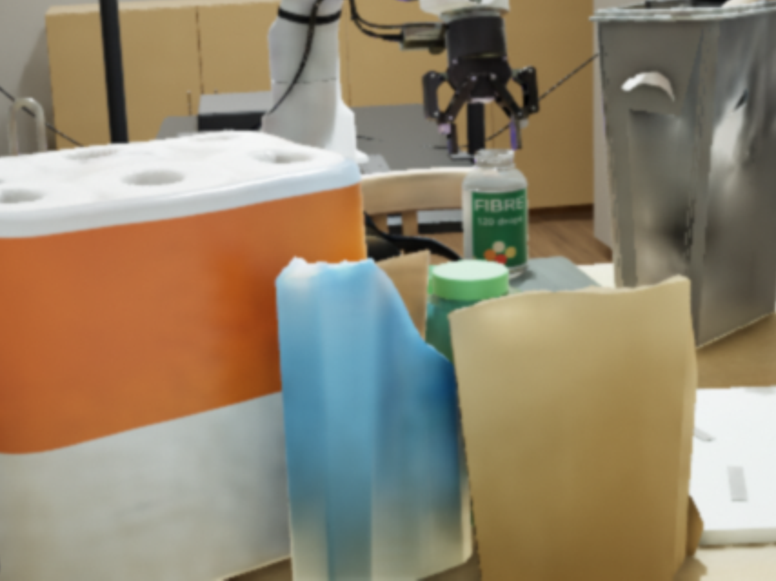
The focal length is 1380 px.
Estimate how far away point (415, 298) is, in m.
1.025
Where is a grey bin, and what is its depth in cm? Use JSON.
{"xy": [682, 209], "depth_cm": 144.3}
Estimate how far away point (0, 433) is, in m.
0.921
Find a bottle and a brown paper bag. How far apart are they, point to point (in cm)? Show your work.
Bottle: at (491, 193), depth ≈ 169.2 cm
Brown paper bag: at (571, 373), depth ≈ 94.8 cm
Gap across the image ≈ 14.4 cm
Depth gap = 169.2 - 94.8 = 74.4 cm
Total distance = √(gap across the image² + depth gap²) = √(14.4² + 74.4²) = 75.8 cm
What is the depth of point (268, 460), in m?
1.020
